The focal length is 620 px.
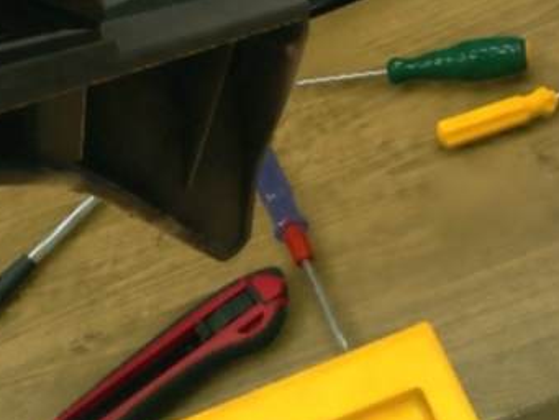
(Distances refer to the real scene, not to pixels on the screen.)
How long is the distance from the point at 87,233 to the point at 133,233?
3.7 centimetres

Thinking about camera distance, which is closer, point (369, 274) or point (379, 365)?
point (379, 365)

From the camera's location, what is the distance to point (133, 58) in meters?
0.108

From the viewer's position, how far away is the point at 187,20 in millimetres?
124

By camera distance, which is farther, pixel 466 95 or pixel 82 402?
pixel 466 95

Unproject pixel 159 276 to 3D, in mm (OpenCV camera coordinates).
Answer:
(-74, 40, 387)

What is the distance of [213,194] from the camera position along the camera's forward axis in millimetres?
170

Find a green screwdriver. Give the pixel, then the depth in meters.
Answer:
(486,68), 0.381 meters

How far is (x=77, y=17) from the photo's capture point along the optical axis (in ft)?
0.352

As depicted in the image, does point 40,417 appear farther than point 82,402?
Yes

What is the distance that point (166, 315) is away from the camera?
36.9 centimetres

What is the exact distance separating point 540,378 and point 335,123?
201mm

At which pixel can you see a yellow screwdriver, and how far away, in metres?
(504, 112), 0.361 metres

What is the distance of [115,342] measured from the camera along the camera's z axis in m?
0.369

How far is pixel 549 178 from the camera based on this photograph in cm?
34.6

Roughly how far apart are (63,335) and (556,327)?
0.274 meters

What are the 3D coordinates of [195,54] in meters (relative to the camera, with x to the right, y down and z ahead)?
(-0.018, -0.034, 0.134)

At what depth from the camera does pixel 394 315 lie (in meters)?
0.327
